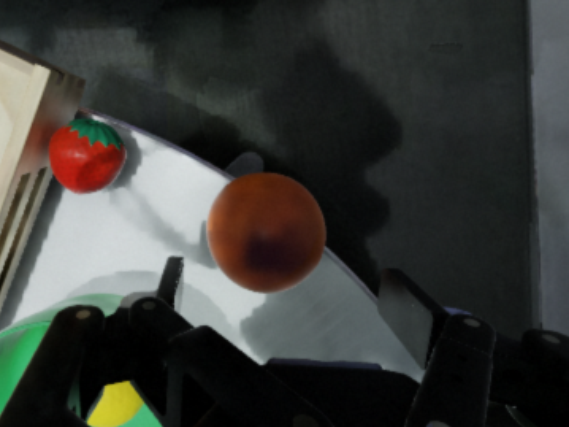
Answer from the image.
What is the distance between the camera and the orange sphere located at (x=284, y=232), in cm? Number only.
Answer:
18.6
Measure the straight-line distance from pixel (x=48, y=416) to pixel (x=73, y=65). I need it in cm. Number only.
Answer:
100.0
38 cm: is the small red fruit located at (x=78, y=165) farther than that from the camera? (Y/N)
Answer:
N.
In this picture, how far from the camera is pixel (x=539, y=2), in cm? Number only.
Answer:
95.6
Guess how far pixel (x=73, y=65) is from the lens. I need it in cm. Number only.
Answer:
80.8
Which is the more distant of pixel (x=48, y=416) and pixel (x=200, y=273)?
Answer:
pixel (x=200, y=273)
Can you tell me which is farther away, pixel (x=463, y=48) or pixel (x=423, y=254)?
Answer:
pixel (x=423, y=254)
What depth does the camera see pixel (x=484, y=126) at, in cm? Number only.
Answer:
106.3
